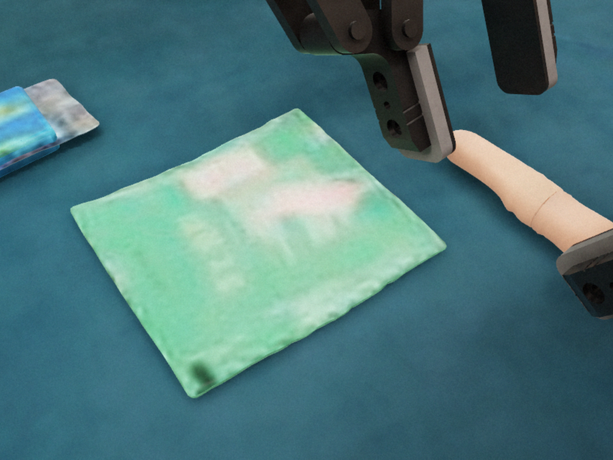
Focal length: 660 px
Query: Is the green flat packet at (x=292, y=208) in excess of 37 centimeters from the lens? Answer yes or no.
Result: No.
Query: is the peach rounded cylinder at (x=505, y=170) further away than 40 centimeters from cam
Answer yes or no.
Result: No.
Query: Can you estimate how far the peach rounded cylinder at (x=505, y=170) is from the green flat packet at (x=292, y=208)? Use centimeters.
Result: 7.6 centimeters.
Query: How far do you reckon the point at (x=54, y=113) is from the point at (x=261, y=219)? Use centimeters.
Result: 10.0 centimeters.
Query: Find the real distance, not the image one, between the point at (x=184, y=371) and the point at (x=546, y=31). Use centimeters.
Result: 16.3 centimeters.
